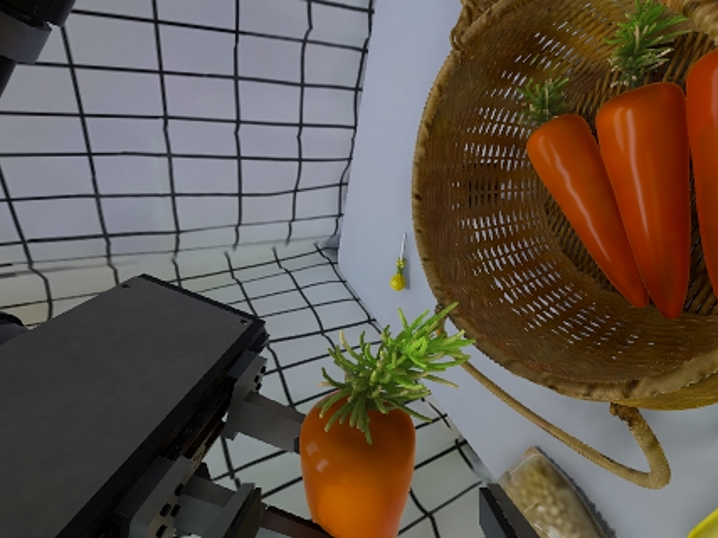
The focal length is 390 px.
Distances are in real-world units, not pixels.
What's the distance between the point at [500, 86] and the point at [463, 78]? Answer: 46 mm
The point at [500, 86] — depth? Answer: 283 mm
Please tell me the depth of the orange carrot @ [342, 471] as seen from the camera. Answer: 138 mm
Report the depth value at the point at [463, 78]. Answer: 253 mm
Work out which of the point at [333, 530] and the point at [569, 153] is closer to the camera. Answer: the point at [333, 530]
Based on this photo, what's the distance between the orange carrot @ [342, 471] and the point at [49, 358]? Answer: 132 mm
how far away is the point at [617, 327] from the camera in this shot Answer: 270 mm
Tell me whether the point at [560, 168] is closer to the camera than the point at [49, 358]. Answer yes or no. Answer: no
